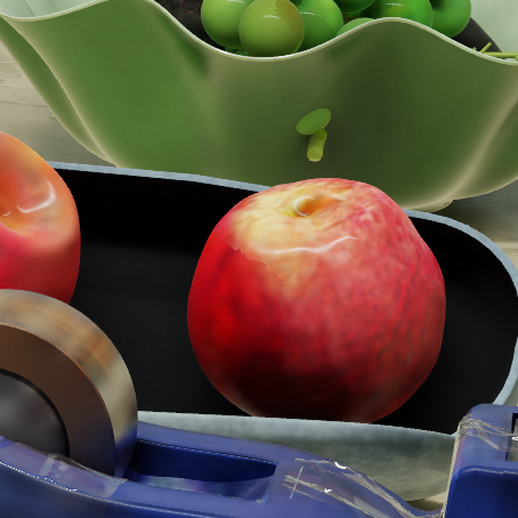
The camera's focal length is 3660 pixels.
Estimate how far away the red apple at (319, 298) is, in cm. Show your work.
Actual size ≈ 5.6 cm
Edges: (189, 291), (446, 306)
Size in pixels = √((446 - 189)² + (306 - 291)²) = 257 px
Depth = focal length · actual size / size in pixels = 3660 · 5.6 / 257 = 79.8 cm
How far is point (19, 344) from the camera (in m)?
0.588
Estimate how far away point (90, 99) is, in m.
1.070
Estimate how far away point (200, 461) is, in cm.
61.5
